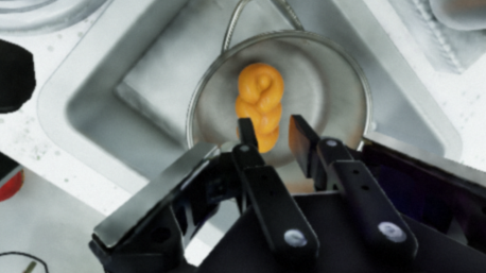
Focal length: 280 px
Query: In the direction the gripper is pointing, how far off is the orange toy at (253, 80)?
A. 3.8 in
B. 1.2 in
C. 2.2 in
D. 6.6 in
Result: C
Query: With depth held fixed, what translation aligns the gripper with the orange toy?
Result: 0.1 in left, 0.7 in up
